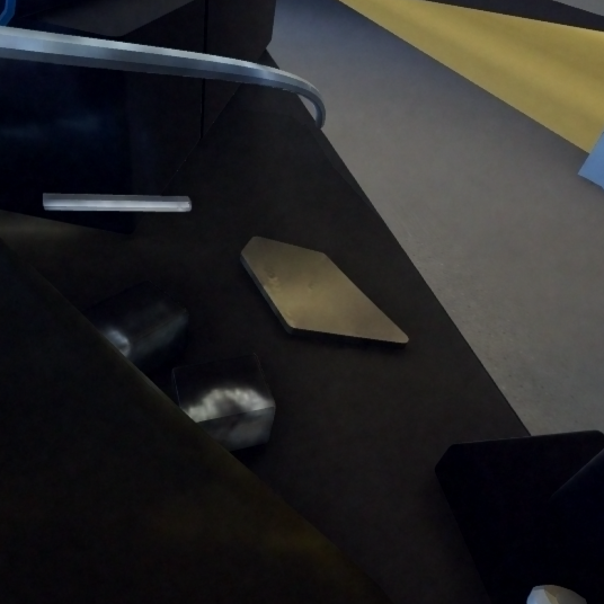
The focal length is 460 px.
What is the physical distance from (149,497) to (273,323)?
0.315 feet

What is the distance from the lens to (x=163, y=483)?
0.085m

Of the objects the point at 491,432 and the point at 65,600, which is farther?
the point at 491,432

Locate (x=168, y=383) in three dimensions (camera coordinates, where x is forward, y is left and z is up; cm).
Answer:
(14.5, 4.2, -2.6)

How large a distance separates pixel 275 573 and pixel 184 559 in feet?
0.050

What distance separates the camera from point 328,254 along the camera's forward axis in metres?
0.215

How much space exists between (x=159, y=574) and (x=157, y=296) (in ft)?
0.288

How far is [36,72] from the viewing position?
0.152 m

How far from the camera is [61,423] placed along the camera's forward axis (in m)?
0.090

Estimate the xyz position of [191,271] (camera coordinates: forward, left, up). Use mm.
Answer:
(188, 46, 13)

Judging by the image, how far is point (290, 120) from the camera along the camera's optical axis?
33.7cm

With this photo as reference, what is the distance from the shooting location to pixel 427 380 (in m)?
0.166

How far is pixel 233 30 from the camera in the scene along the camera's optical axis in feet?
0.990

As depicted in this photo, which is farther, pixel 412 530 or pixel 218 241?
pixel 218 241

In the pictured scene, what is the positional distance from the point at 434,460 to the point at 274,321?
73 millimetres

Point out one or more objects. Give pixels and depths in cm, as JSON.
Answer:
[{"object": "small metal plate", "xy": [293, 272], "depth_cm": 19.2}]

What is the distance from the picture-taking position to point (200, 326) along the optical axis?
0.166 metres

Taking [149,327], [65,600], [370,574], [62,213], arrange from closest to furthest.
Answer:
[65,600] < [370,574] < [149,327] < [62,213]
